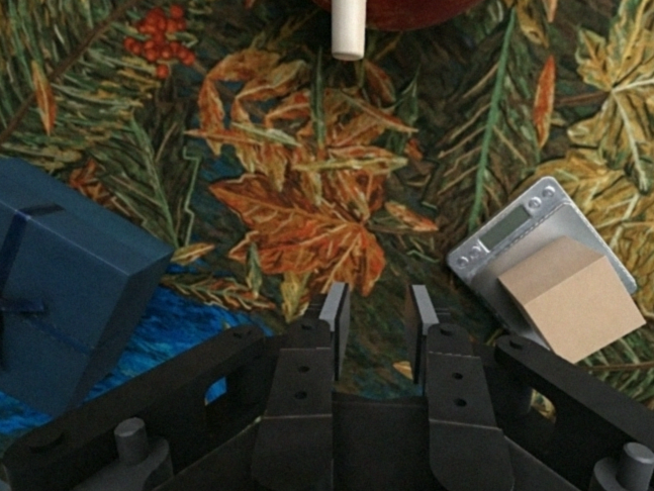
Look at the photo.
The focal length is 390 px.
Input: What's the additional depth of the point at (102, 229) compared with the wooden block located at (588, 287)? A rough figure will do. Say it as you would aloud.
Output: three inches
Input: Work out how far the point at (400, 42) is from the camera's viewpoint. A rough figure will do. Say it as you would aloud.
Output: eleven inches
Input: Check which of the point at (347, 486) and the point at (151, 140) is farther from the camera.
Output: the point at (151, 140)
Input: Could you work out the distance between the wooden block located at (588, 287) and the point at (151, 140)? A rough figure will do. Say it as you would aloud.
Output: fourteen inches
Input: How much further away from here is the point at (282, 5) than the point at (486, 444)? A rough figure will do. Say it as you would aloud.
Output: nine inches
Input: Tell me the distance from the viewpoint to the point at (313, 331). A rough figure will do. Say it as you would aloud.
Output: four inches
